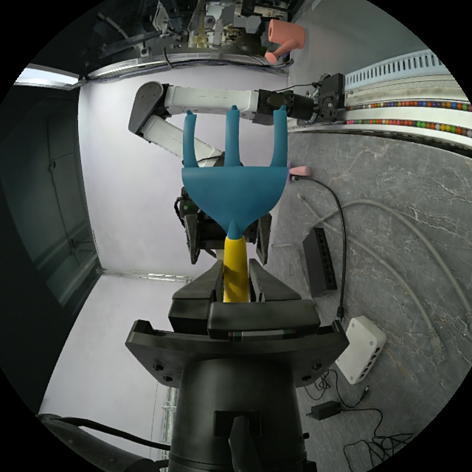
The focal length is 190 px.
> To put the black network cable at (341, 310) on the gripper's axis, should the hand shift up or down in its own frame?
down
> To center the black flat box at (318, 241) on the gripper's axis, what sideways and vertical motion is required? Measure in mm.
172 mm to the right, then 79 mm down
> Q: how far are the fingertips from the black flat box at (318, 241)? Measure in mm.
264 mm
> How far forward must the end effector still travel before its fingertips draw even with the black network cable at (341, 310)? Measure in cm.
5.1 cm
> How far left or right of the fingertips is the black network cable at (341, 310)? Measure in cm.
18.7 cm to the right
